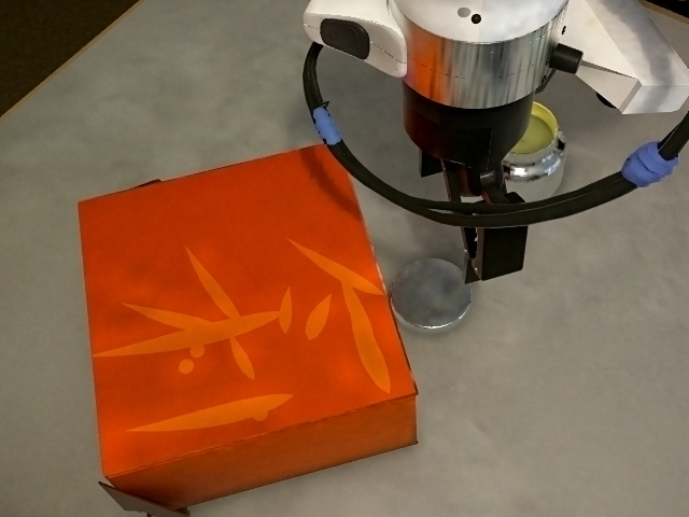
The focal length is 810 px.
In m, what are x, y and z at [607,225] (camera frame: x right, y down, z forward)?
(0.219, -0.027, 0.679)

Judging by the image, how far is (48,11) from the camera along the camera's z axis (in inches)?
77.95

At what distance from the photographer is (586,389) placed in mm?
608

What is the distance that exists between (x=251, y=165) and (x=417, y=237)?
161mm

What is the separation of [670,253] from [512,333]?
14.9 cm

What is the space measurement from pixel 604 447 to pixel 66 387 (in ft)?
1.345

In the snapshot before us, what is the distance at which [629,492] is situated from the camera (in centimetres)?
56.7

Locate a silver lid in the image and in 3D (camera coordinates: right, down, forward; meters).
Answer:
(430, 306), at (0.067, 0.037, 0.637)

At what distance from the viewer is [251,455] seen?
0.523 meters

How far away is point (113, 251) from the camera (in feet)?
1.891

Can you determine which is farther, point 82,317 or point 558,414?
point 82,317

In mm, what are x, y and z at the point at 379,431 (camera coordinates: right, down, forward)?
(23, 116, 547)

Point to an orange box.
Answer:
[220,401]

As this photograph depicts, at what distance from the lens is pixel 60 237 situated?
2.338 feet

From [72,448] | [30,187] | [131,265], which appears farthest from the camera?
[30,187]

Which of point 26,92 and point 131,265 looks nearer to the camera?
point 131,265

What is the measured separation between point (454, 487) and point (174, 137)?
1.336ft

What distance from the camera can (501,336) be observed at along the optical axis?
0.634 meters

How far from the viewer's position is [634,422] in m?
0.592
